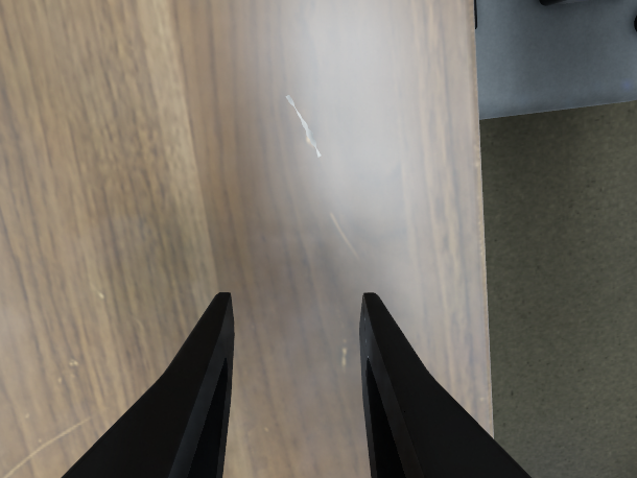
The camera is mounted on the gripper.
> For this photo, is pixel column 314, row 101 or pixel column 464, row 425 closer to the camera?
pixel column 464, row 425
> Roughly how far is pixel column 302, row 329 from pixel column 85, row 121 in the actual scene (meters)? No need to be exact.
0.12
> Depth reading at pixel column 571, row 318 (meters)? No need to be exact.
1.19
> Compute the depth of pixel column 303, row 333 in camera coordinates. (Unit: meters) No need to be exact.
0.23
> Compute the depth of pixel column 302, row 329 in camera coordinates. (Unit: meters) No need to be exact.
0.23
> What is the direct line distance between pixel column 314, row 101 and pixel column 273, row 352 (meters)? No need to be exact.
0.10
